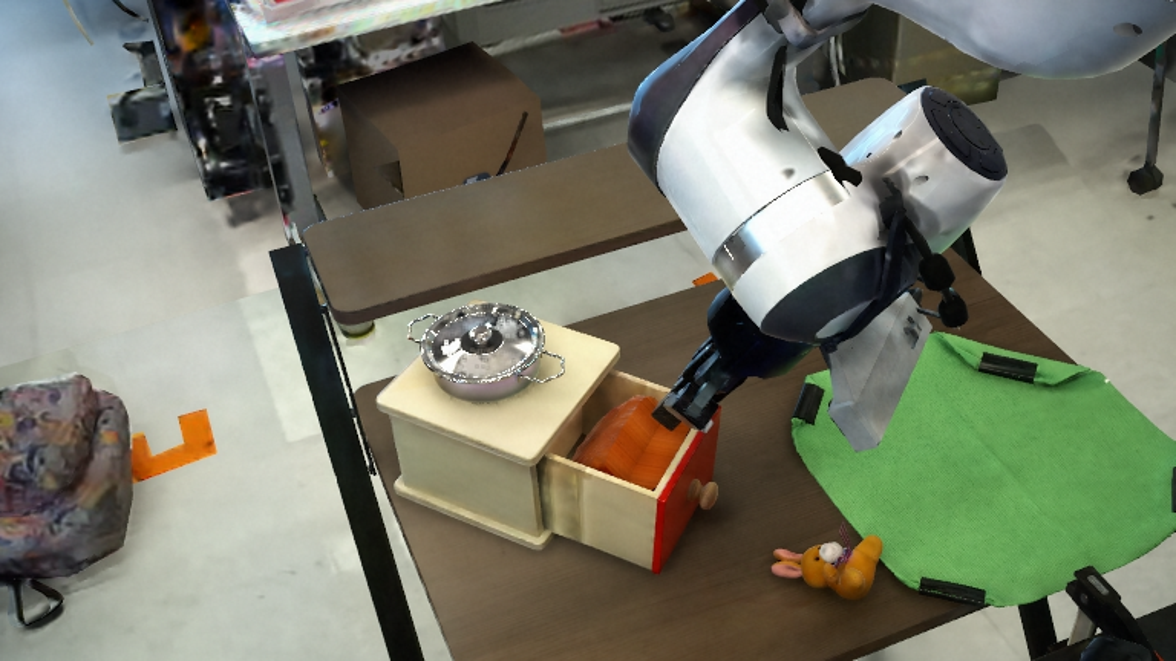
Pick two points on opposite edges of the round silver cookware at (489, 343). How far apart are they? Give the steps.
Real span ≈ 9.8 cm
Opposite edges: (421, 343), (541, 343)
Span in the image = 541 − 421 = 120 px
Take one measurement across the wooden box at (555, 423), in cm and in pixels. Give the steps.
Real span ≈ 18.1 cm
Opposite edges: (510, 540), (590, 336)
Span in the image = √((590 − 510)² + (540 − 336)²) = 219 px
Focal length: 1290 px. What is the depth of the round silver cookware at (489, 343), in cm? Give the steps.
Distance from the camera = focal length × real span / span in the image = 1290 × 9.8 / 120 = 105.4 cm
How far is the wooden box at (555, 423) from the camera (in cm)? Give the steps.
Distance from the camera = focal length × real span / span in the image = 1290 × 18.1 / 219 = 106.6 cm
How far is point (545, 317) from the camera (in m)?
2.42
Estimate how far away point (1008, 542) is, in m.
1.03
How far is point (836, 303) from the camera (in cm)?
69.9
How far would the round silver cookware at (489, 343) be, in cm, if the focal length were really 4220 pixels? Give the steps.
Distance from the camera = focal length × real span / span in the image = 4220 × 9.8 / 120 = 344.6 cm
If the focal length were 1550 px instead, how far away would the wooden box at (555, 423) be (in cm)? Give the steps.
Distance from the camera = focal length × real span / span in the image = 1550 × 18.1 / 219 = 128.1 cm
